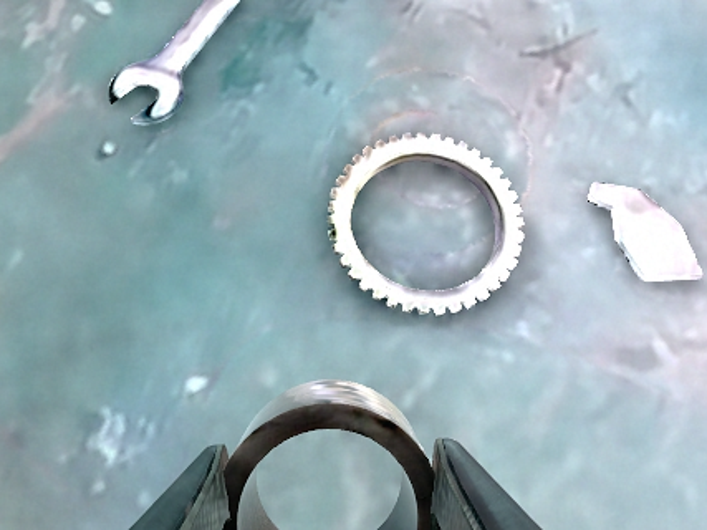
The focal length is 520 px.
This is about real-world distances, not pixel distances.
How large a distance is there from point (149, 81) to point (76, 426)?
14.5 centimetres

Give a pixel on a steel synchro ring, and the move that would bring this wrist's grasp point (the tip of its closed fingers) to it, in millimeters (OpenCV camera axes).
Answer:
(439, 297), offset (38, -25, 107)

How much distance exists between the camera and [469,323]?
0.683ft

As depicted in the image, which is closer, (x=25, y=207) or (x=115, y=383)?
(x=115, y=383)

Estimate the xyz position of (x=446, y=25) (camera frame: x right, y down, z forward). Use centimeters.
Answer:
(4.6, -11.9, 26.0)

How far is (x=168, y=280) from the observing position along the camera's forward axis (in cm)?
20.8

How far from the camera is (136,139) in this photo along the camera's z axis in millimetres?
229

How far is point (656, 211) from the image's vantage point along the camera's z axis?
225 mm

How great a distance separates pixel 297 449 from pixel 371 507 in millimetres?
33

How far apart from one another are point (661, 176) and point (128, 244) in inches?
9.25

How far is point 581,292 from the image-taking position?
21.5cm

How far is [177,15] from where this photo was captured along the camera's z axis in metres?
0.253

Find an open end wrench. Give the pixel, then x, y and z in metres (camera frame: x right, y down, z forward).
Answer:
(189, 37), at (-0.075, -0.105, 0.241)

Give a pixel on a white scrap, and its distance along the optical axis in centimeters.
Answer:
[631, 207], 22.5 centimeters

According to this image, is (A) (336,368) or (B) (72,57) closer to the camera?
(A) (336,368)

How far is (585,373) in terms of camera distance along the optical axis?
0.204 metres

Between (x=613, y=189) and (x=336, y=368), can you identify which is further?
(x=613, y=189)

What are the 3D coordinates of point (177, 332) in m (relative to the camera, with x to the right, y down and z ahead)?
(-0.067, 0.026, 0.201)

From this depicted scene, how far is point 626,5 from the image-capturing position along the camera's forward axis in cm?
27.1

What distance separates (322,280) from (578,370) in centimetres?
10.7
